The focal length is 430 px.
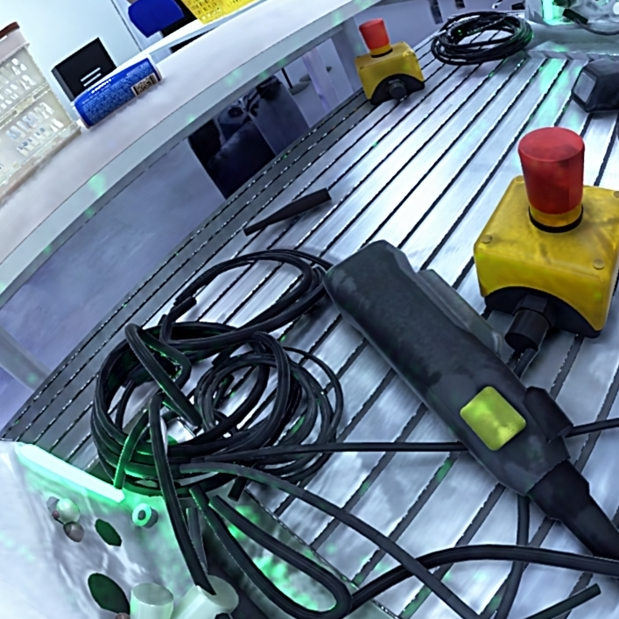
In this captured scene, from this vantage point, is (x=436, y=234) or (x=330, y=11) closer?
(x=436, y=234)

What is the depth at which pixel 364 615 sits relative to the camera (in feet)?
0.53

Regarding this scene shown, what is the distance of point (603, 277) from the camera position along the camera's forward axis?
16.8cm

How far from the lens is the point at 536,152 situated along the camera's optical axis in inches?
6.63

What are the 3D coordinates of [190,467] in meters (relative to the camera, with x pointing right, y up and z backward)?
(-0.058, -0.078, -0.197)

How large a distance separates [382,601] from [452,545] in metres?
0.04

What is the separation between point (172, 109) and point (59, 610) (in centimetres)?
38.2

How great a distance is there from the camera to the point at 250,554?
20.3 cm

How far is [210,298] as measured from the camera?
37.5cm

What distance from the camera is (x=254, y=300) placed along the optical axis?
348 mm

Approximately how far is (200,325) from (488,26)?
1.733 feet

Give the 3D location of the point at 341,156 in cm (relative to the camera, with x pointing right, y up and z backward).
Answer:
(3.4, 16.8, -45.3)

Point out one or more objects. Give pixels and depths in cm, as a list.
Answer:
- emergency stop button [383,77]: 47.5 cm
- dark grey handheld controller [416,329]: 21.6 cm

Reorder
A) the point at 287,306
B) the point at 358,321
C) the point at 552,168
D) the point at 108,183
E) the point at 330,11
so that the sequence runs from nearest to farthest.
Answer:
the point at 552,168 → the point at 358,321 → the point at 287,306 → the point at 108,183 → the point at 330,11

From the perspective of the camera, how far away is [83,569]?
0.456ft

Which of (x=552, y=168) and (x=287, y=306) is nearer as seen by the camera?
(x=552, y=168)

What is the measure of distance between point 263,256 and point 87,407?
0.21 meters

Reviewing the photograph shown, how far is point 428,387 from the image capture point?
7.83 inches
